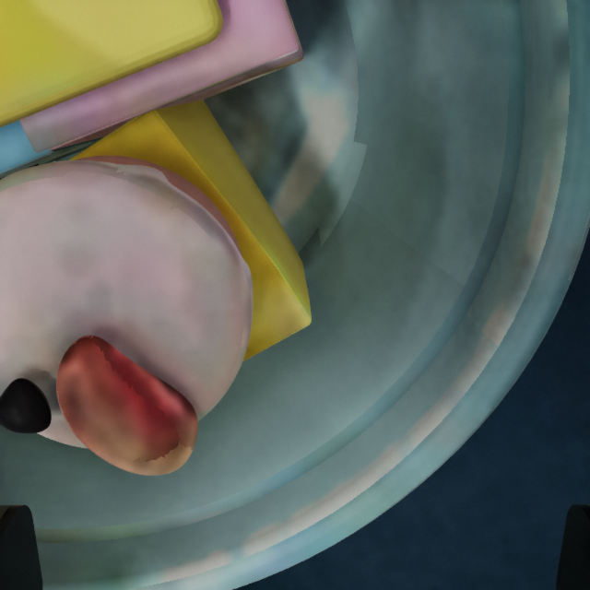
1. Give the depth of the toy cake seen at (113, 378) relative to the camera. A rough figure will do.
Looks like 13 cm.
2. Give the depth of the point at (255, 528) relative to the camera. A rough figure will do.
Looks like 16 cm.
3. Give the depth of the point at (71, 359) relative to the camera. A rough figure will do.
Looks like 13 cm.
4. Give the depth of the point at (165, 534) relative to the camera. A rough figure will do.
Looks like 18 cm.
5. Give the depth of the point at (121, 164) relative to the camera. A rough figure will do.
Looks like 14 cm.
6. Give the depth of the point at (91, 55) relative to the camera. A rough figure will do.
Looks like 14 cm.
